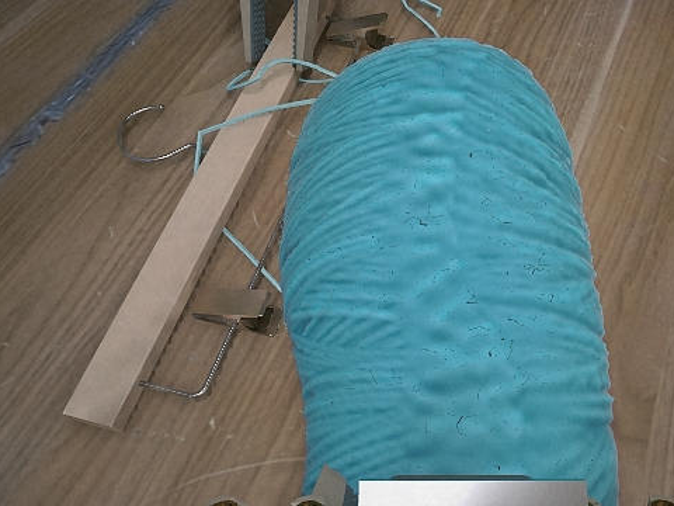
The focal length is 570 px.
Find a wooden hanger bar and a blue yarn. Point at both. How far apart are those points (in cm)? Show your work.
Wooden hanger bar: pixel (128, 342), depth ≈ 30.0 cm
Blue yarn: pixel (403, 311), depth ≈ 15.0 cm
Offset across the image ≈ 15.0 cm
Depth offset = 30.0 − 15.0 = 15.0 cm
Total distance = √(offset across the image² + depth offset²) = √(15.0² + 15.0²) = 21.2 cm
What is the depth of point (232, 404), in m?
0.30
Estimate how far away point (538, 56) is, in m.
0.44
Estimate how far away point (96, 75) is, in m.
0.43
